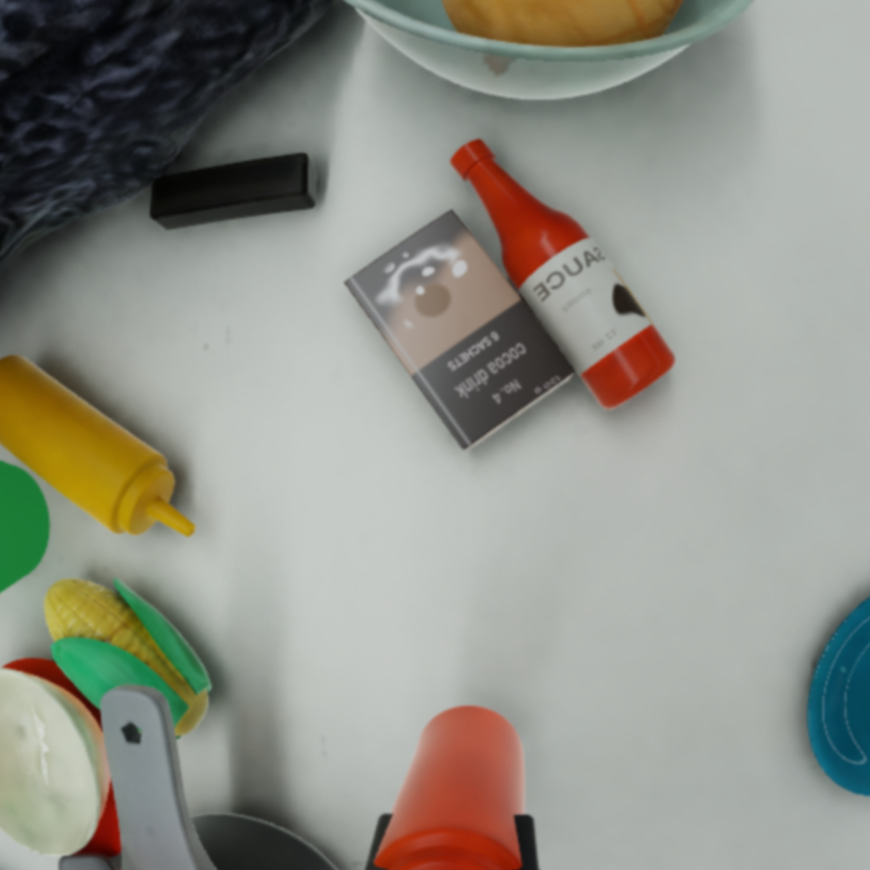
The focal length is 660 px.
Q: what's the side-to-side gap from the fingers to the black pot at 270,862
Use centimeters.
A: left 7.4 centimeters
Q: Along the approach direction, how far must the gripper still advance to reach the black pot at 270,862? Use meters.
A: about 0.059 meters
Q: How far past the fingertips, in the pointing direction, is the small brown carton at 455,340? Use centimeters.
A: about 9.4 centimeters
